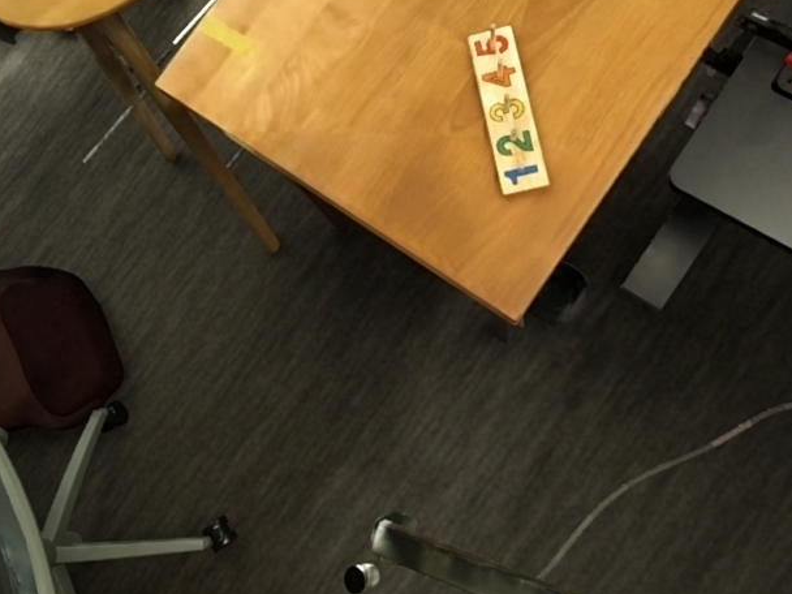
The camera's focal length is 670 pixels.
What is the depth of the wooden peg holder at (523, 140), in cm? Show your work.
Real size ~ 20.1 cm
Opposite edges: (489, 31), (526, 192)
Size in the image = sqrt((526 - 489)**2 + (192 - 31)**2) = 165 px
Distance = focal length * real size / size in the image = 670 * 20.1 / 165 = 81.6 cm
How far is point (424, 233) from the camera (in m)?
0.825
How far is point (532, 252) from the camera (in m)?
0.793
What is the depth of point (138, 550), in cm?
148.2
